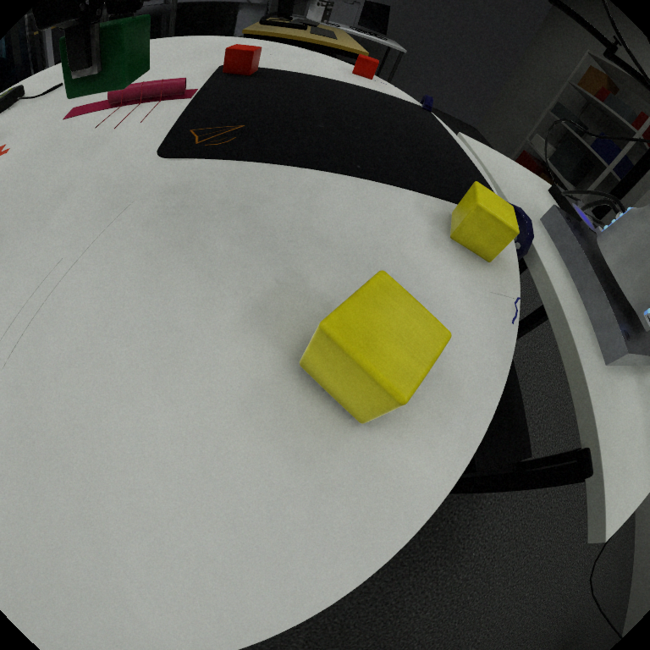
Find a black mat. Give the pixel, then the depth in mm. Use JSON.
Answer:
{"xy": [379, 123], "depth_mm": 359}

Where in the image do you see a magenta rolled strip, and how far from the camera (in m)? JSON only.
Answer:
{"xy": [162, 90], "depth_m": 0.264}

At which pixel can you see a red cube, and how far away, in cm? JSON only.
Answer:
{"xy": [240, 60], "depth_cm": 33.1}

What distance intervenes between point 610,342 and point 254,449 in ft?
1.367

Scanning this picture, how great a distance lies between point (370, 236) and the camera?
0.227 meters

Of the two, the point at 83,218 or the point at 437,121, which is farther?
the point at 437,121

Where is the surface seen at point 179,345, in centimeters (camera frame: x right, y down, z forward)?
(-7.9, 1.1, 14.8)

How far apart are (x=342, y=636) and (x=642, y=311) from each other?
111.9 cm

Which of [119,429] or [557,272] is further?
[557,272]

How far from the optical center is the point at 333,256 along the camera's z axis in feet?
0.676

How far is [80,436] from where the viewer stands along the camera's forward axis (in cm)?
10.9

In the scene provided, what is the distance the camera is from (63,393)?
4.51 inches

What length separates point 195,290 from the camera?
166 millimetres

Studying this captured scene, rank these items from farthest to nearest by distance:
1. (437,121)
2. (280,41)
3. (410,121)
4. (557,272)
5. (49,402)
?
(280,41) → (437,121) → (410,121) → (557,272) → (49,402)

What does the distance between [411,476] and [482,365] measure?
10.1cm

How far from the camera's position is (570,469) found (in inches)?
14.15

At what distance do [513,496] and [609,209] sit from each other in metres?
1.123

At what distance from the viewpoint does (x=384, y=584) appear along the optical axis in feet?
2.264

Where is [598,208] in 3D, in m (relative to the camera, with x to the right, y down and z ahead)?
(0.722, -0.307, 0.505)

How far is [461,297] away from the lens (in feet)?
0.735
